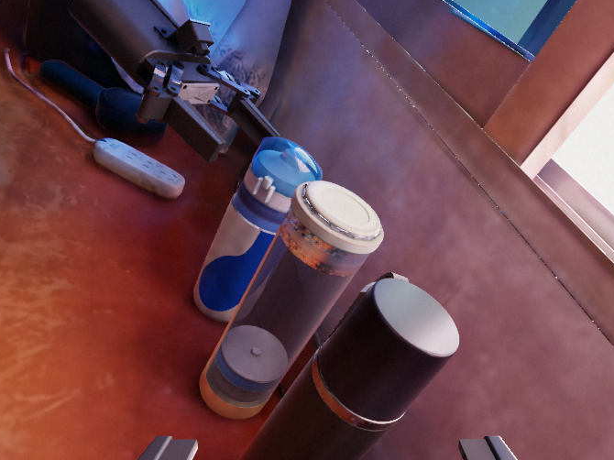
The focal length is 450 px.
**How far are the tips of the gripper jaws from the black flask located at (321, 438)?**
0.122 m

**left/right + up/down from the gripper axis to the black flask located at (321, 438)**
left 0.007 m, then down 0.066 m

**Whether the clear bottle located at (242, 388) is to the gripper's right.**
no

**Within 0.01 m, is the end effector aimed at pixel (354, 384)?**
no

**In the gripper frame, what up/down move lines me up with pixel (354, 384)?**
down 0.026 m

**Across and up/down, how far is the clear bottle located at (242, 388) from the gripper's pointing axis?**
left 0.080 m, then down 0.100 m

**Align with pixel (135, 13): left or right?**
left

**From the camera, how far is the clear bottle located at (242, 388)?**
0.388 m

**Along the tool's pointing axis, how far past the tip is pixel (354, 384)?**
0.090 m

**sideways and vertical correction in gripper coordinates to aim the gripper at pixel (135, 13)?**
left 0.187 m, then up 0.224 m

